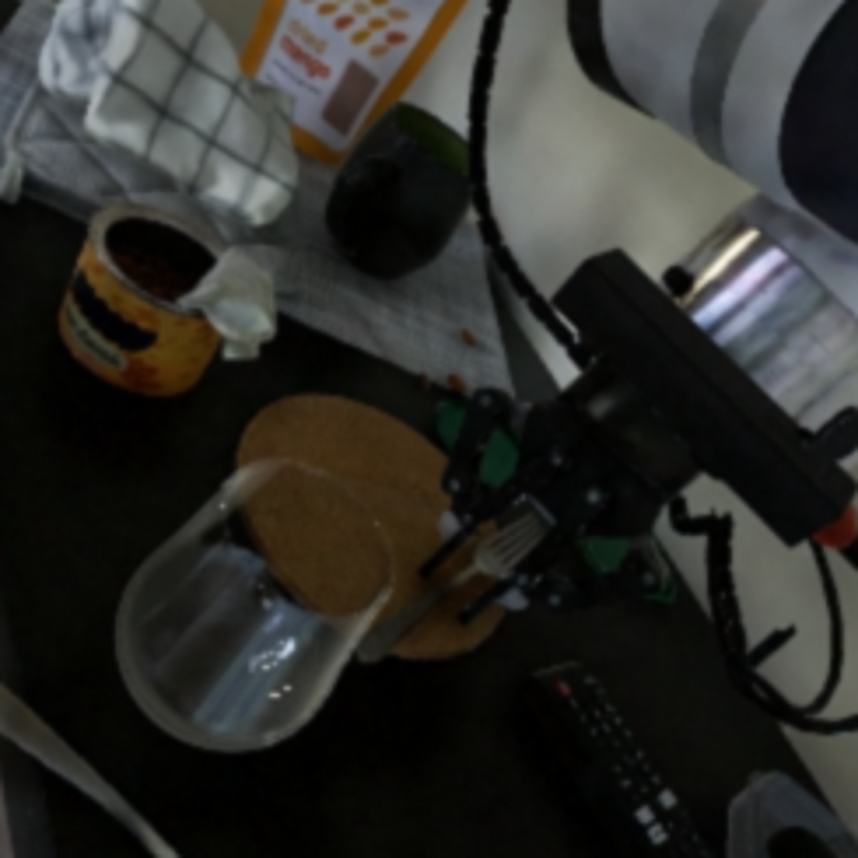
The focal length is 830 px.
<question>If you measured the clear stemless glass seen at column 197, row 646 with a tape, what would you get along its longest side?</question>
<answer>0.112 metres</answer>
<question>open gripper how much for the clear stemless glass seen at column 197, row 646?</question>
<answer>0.080 metres</answer>
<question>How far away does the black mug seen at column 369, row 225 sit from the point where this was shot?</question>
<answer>0.621 metres</answer>
